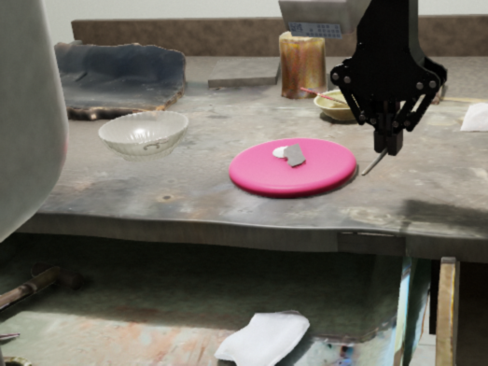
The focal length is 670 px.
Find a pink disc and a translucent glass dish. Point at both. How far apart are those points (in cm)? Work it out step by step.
Pink disc: at (310, 176), depth ≈ 61.4 cm
Translucent glass dish: at (118, 134), depth ≈ 72.7 cm
Gap in the image plane ≈ 21.1 cm
Depth gap = 72.7 − 61.4 = 11.3 cm
Straight-line distance = √(gap in the image plane² + depth gap²) = √(21.1² + 11.3²) = 23.9 cm
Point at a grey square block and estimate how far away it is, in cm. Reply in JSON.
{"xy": [236, 73], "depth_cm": 93.3}
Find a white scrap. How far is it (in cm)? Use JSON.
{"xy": [268, 347], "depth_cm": 53.0}
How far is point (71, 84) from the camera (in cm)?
90.7
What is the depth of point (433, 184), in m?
0.605
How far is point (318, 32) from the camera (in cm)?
40.1
